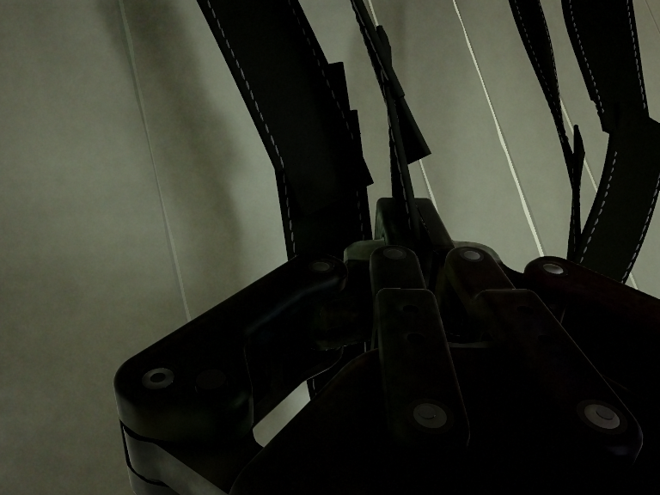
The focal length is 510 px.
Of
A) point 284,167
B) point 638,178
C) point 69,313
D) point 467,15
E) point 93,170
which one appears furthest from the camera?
point 467,15

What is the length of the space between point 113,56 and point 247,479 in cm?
25.8

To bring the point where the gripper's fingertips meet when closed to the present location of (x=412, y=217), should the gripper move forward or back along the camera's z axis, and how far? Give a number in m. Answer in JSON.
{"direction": "back", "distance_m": 0.031}

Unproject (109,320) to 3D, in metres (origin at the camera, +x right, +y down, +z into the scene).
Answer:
(-0.100, 0.033, 0.233)

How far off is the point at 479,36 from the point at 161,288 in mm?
304

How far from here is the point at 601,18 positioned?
0.234 metres

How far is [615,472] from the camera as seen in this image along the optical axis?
0.241 ft

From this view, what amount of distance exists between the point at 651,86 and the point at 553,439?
1.653 ft

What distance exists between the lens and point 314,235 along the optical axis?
0.579 ft

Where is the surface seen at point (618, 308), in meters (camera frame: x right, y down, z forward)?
(0.062, 0.013, 0.110)

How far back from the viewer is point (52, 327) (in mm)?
223

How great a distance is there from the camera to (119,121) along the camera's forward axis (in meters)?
0.261

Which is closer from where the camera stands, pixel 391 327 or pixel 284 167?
pixel 391 327

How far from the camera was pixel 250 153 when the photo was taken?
28.6 cm

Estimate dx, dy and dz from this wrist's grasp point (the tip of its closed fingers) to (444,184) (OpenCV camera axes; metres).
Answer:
(0.052, -0.034, 0.164)

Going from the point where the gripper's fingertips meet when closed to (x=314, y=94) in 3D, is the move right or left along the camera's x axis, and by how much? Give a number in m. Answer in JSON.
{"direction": "left", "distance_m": 0.029}

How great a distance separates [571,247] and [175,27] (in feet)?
0.778

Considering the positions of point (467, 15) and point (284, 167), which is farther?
point (467, 15)

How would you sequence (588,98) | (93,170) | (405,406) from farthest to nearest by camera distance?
(588,98) → (93,170) → (405,406)

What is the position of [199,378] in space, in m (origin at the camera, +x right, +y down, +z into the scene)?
(-0.021, 0.021, 0.084)

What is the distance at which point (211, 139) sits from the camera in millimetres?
279

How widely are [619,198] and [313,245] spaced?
117mm

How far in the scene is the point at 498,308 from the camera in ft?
0.329

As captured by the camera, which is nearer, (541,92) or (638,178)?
(638,178)

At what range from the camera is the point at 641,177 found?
7.92 inches

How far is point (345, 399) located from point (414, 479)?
0.018m

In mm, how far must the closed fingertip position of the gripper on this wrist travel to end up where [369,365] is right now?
85
